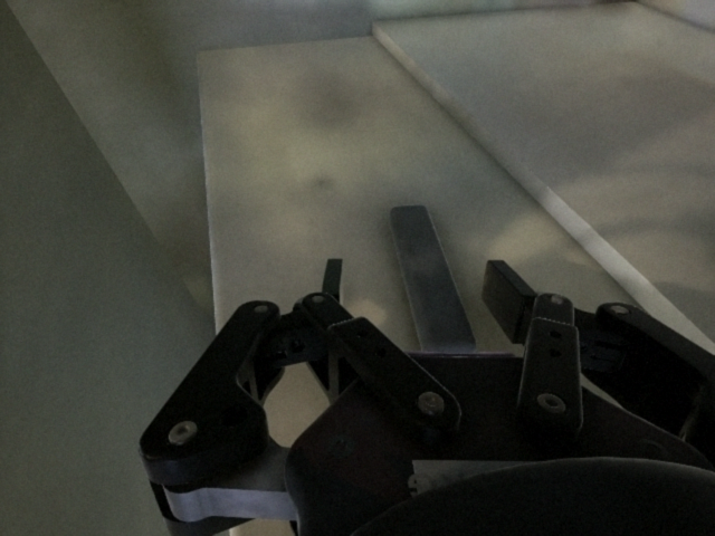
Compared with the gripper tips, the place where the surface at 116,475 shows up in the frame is lower.
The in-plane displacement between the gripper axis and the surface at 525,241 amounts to 7.5 cm right and 0.1 cm up.
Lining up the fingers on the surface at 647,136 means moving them 19.3 cm right and 5.6 cm up.
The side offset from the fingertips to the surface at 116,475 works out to 24.1 cm left.
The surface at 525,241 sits 20.7 cm from the camera.
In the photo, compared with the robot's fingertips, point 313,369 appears lower.
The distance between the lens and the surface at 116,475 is 30.4 cm.
